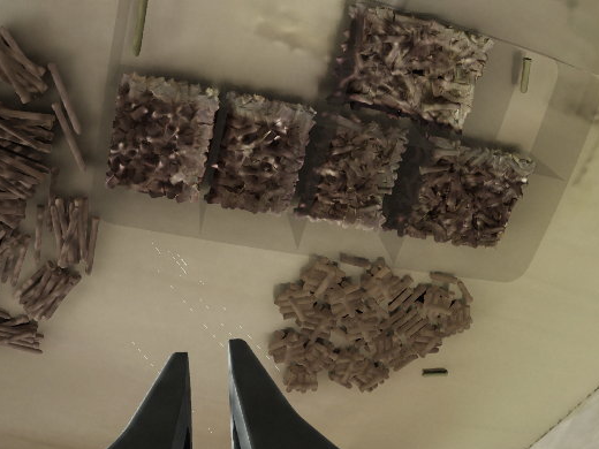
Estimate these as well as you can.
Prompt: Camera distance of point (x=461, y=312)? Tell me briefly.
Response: The distance between the lens and point (x=461, y=312) is 18.3 centimeters.

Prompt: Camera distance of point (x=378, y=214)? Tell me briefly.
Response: The distance between the lens and point (x=378, y=214) is 15.4 centimeters.

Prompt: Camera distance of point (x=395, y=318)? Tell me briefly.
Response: The distance between the lens and point (x=395, y=318) is 18.1 centimeters.

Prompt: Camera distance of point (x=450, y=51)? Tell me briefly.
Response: The distance between the lens and point (x=450, y=51) is 13.4 centimeters.

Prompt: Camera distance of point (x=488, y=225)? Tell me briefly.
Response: The distance between the lens and point (x=488, y=225) is 16.4 centimeters.

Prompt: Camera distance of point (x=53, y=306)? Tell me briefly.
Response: The distance between the lens and point (x=53, y=306) is 15.8 centimeters.

